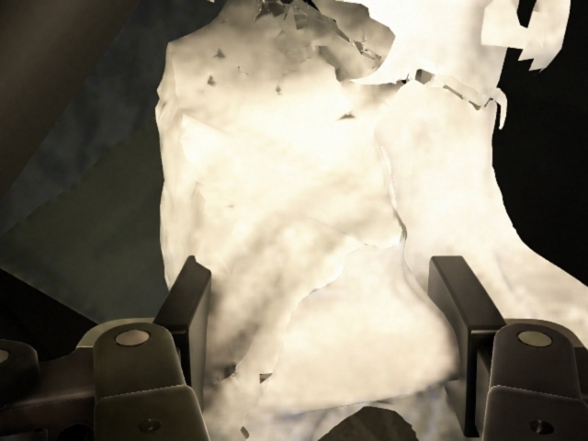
[request] Of point (x=571, y=214) and point (x=438, y=318), which lies nearer to the camera?
[reply] point (x=438, y=318)
[request] How do point (x=377, y=118) and point (x=255, y=8) compare, which is closer to the camera?
[reply] point (x=377, y=118)
[request] Find which of point (x=8, y=218) and point (x=267, y=39) lies farther from the camera.
[reply] point (x=8, y=218)
[request] In this picture, how far from the camera is point (x=17, y=315)? Use m.
[reply] 0.910
